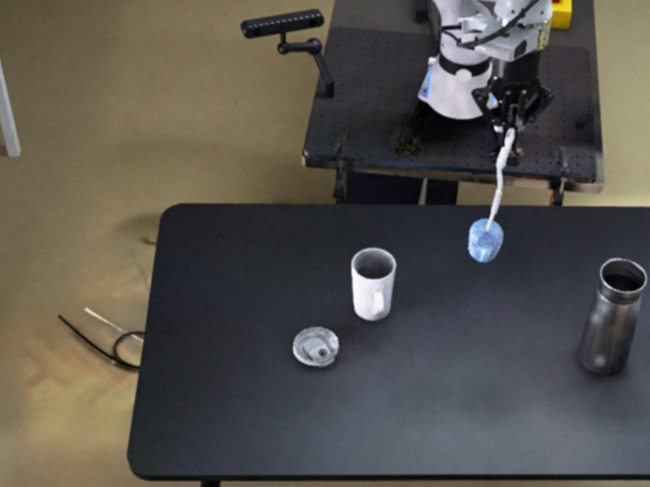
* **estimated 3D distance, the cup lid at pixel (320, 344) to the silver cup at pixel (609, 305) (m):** 0.55
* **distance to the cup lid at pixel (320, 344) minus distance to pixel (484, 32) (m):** 0.53
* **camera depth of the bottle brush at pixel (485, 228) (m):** 2.10
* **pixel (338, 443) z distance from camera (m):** 2.17
